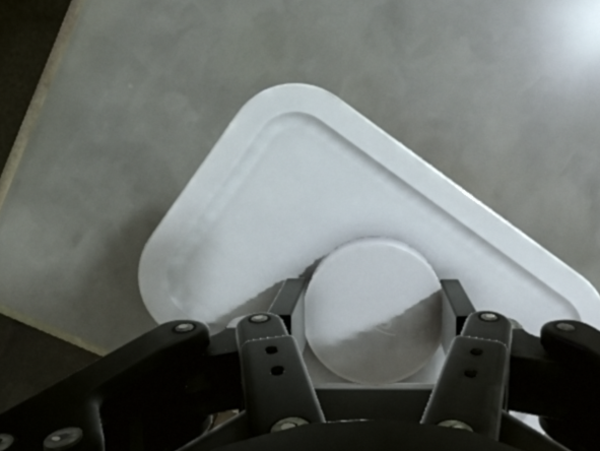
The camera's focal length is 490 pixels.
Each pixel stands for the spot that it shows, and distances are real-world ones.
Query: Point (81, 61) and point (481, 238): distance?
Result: 0.339 meters
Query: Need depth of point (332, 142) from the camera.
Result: 0.171 meters
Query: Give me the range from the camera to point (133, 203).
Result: 0.397 meters
